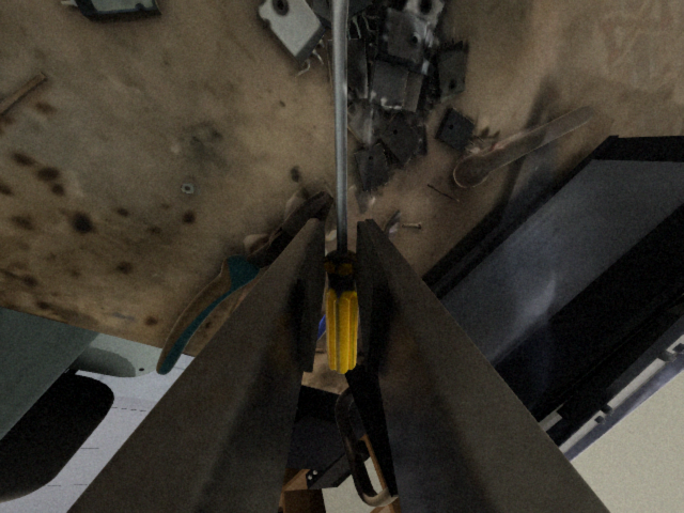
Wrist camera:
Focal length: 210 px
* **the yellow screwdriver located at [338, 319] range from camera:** 9.8 centimeters.
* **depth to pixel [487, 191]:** 19.5 centimeters.
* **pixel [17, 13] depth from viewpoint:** 7.8 centimeters.
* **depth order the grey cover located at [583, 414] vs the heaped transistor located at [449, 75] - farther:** The heaped transistor.
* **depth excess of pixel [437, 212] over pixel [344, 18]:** 12.1 centimeters.
